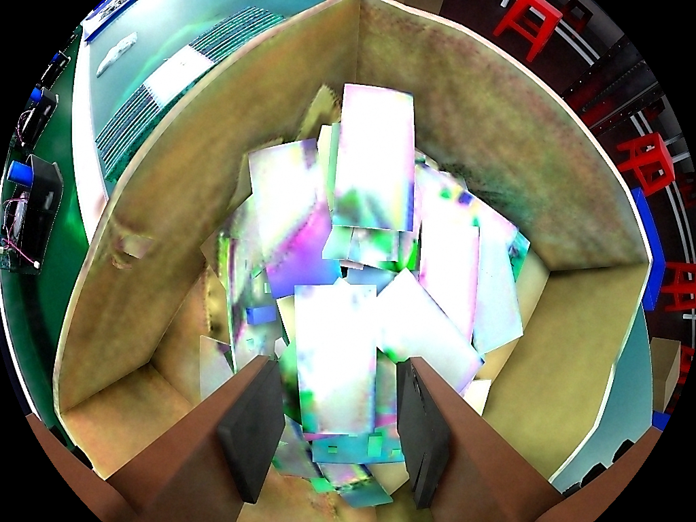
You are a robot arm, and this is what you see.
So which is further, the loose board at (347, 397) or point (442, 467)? The loose board at (347, 397)
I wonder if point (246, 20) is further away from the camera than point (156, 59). No
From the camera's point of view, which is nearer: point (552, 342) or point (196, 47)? Point (552, 342)
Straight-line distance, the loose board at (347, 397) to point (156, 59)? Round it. 13 inches
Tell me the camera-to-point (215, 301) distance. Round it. 5 inches
